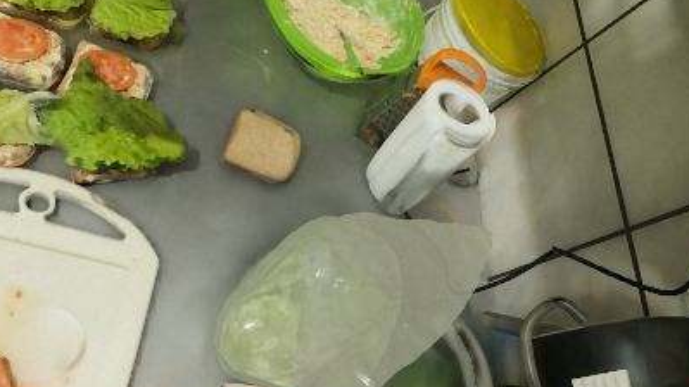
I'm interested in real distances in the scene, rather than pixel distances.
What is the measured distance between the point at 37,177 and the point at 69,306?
14.9 centimetres

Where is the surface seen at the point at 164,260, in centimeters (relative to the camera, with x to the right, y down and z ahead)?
(-21.1, 7.8, 63.1)

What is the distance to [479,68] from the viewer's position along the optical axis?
0.70 meters

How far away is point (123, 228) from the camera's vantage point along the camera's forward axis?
611 mm

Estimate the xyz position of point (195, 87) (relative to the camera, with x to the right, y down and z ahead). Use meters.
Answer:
(-0.205, -0.147, 0.737)

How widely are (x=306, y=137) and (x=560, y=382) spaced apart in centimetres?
47.6

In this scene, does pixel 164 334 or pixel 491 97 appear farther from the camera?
pixel 491 97

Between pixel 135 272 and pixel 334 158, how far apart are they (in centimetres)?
33.0

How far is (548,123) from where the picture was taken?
0.81 meters

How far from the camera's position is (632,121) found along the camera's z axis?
681mm

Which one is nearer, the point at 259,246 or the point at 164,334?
the point at 164,334

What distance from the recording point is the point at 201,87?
0.74 meters

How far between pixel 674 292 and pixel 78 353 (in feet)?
1.97

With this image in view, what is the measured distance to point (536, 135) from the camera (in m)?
0.83

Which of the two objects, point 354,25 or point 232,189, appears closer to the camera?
point 232,189

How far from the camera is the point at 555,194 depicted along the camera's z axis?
30.45 inches

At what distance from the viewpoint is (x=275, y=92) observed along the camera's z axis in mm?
798
